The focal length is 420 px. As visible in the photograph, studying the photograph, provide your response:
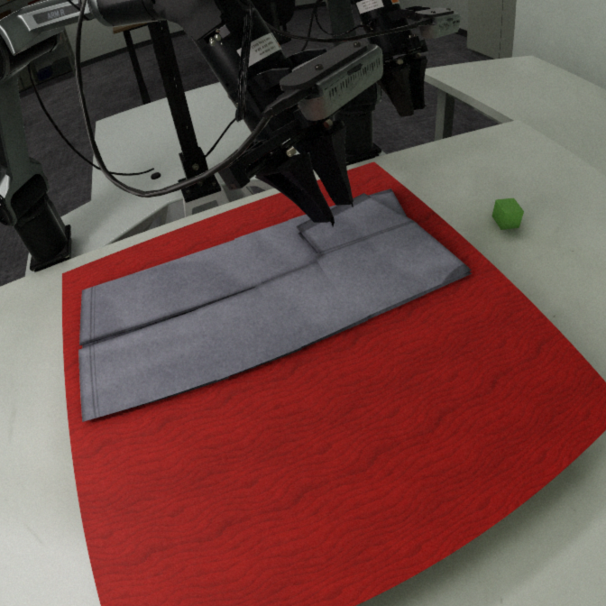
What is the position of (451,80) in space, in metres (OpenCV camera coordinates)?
(0.433, -0.612, 1.004)

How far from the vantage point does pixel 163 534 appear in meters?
0.276

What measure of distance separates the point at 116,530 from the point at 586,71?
1616mm

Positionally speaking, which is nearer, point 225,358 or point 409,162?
point 225,358

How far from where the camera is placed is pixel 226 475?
308mm

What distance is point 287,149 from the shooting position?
0.316 metres

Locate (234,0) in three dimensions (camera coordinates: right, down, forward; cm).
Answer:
(-4.6, -22.1, 24.4)

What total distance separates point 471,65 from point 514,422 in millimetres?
1206

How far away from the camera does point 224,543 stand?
0.272 m

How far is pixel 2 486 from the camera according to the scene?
1.197 feet

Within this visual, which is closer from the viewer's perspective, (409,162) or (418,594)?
(418,594)

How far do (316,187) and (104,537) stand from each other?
337mm

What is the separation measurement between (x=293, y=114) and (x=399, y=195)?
26.8cm

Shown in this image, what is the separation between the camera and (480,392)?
1.099 ft

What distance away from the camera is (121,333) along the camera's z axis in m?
0.403

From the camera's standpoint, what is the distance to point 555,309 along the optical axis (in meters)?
0.472

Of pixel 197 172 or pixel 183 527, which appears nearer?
pixel 183 527

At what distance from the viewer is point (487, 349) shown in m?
0.362

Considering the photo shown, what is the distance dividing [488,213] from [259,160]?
44.2 centimetres

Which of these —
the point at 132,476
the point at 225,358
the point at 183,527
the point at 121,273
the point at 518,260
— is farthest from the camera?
the point at 518,260

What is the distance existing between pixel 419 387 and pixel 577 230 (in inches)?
17.38

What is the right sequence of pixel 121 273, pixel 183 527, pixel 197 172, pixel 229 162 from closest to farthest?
pixel 229 162 → pixel 183 527 → pixel 121 273 → pixel 197 172

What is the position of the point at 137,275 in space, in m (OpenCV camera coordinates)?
(-0.191, -0.030, 0.453)
